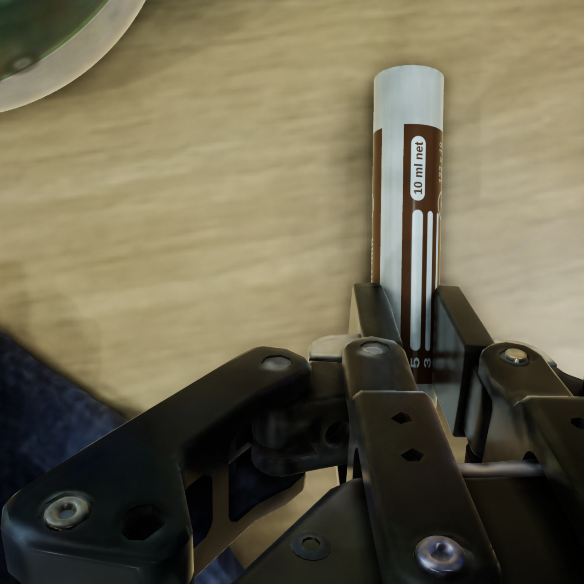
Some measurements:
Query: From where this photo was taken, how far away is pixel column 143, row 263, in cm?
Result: 18 centimetres.
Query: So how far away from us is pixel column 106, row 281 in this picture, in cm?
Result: 18 centimetres.
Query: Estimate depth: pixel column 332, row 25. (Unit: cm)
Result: 19 centimetres.
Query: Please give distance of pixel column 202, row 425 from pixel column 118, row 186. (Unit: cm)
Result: 10 centimetres.
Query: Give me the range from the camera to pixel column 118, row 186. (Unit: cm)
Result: 18 centimetres.
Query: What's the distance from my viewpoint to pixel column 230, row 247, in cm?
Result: 18 centimetres.
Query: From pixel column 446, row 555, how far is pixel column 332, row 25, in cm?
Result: 16 centimetres.
